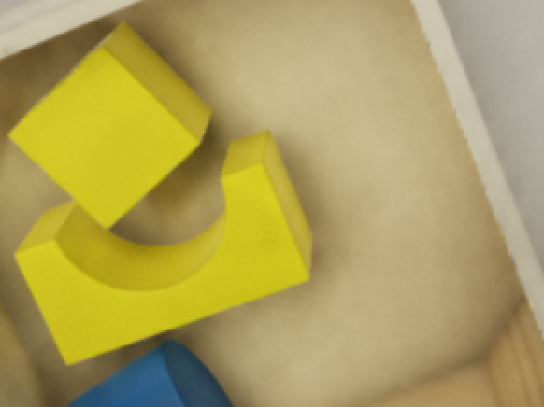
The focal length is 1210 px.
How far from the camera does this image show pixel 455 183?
29.5 centimetres

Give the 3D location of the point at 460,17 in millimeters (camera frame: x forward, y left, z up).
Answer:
(286, -45, 45)

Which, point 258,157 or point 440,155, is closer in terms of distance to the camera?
point 258,157

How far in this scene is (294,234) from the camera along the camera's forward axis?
27.1 cm

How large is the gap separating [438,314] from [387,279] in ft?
0.053

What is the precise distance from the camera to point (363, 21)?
28.3cm

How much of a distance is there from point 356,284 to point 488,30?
7.1 centimetres

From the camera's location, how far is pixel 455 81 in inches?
8.94

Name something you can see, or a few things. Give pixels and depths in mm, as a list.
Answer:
- yellow block (94, 297): 275 mm

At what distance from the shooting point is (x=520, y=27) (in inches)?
11.25

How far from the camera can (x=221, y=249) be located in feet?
0.886

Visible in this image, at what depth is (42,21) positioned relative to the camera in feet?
0.746

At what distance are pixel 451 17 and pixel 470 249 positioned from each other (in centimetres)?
5.8

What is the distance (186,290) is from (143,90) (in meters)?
0.047

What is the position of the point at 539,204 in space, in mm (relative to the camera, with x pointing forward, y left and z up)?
(299, -67, 0)

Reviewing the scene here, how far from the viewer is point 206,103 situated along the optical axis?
0.954 ft

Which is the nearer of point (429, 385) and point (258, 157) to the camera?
point (258, 157)
